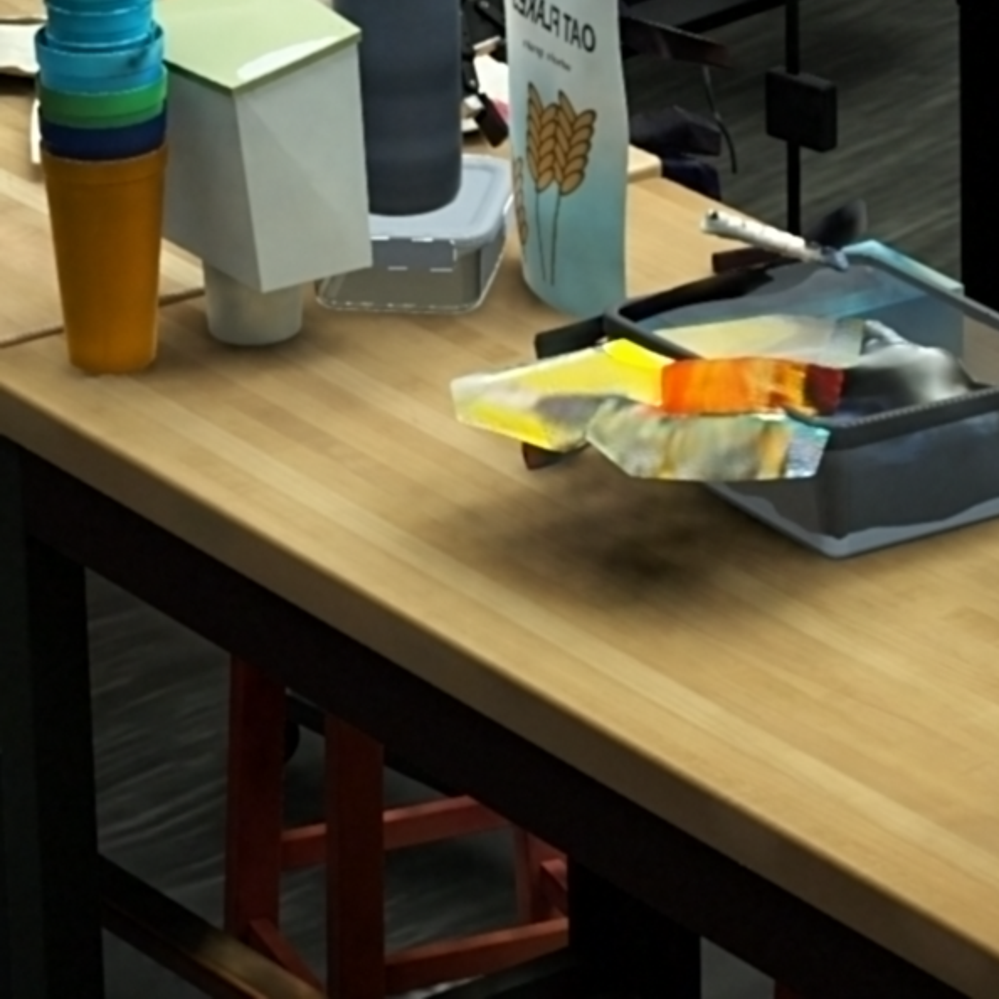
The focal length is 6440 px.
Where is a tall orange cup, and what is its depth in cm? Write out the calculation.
Pixel: (121, 254)
Endpoints: (55, 257), (161, 253)
Apparent size = sqrt((161 - 55)^2 + (257 - 253)^2) = 106 px
Real size ≈ 7.1 cm
Depth = focal length * real size / apparent size = 6440 * 7.1 / 106 = 431.4 cm
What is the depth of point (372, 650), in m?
4.068
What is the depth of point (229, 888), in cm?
533.3
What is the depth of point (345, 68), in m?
4.355
